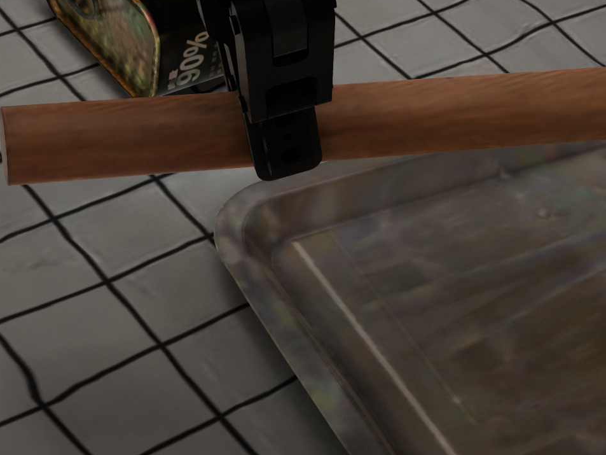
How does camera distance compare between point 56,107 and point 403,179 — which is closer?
point 56,107

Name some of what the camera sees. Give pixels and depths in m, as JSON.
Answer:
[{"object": "wooden rolling pin", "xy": [342, 121], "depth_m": 0.444}]

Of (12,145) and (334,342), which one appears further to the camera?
(334,342)

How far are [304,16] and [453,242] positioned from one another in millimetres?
222

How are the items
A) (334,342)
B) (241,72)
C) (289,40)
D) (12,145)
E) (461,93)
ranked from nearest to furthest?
(289,40) → (241,72) → (12,145) → (461,93) → (334,342)

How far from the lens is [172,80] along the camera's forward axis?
0.575m

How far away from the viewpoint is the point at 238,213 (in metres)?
0.520

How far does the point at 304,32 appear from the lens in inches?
13.66

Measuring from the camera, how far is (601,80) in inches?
18.59

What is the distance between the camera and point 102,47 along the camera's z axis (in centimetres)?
60.1

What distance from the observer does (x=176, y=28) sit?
56.0 centimetres

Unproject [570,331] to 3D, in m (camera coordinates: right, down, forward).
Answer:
(0.103, 0.040, 0.519)

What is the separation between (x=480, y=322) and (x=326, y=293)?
6.0 cm

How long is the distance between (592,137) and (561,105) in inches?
0.81

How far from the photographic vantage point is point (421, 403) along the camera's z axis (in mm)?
483

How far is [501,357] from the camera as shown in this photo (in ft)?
1.656

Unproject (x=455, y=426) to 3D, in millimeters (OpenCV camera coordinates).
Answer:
(54, 70, 478)

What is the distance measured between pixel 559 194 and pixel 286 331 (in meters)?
0.159
